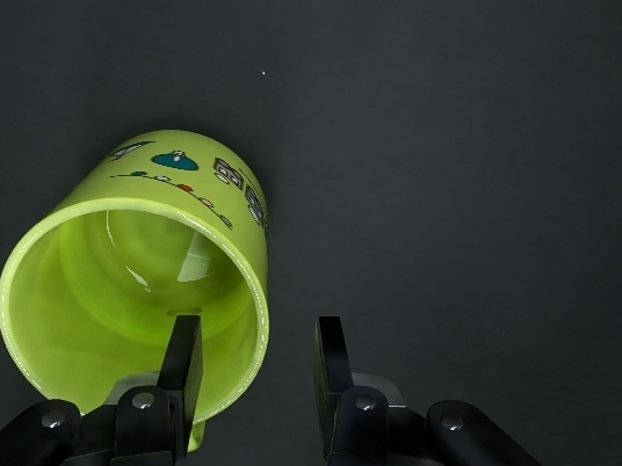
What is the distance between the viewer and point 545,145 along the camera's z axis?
0.266 metres

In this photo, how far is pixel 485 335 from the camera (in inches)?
11.90

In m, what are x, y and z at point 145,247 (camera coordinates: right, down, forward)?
(-0.076, 0.007, 0.263)

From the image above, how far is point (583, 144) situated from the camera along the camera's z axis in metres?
0.267

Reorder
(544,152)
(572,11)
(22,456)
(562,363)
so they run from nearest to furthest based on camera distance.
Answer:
(22,456) < (572,11) < (544,152) < (562,363)

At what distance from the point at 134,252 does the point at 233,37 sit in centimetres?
10.4

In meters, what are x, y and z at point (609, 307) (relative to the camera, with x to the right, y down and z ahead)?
(0.148, 0.038, 0.300)

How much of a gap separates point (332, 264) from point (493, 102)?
0.101 m

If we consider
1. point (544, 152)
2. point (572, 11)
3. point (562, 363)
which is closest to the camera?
point (572, 11)

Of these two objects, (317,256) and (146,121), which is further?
(317,256)

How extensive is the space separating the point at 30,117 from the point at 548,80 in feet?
0.723

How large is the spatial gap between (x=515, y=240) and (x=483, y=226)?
1.8 centimetres

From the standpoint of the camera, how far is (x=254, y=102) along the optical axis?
0.820ft

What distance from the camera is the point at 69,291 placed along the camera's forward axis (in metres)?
0.225

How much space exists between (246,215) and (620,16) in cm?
17.2

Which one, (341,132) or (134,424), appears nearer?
(134,424)

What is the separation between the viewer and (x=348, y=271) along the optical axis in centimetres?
28.3

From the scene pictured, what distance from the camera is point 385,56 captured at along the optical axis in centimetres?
24.7

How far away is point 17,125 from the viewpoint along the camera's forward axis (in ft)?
0.809

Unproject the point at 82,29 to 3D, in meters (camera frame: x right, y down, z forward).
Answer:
(-0.093, -0.082, 0.234)

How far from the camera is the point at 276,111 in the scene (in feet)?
0.827

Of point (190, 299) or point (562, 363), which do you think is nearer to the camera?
point (190, 299)
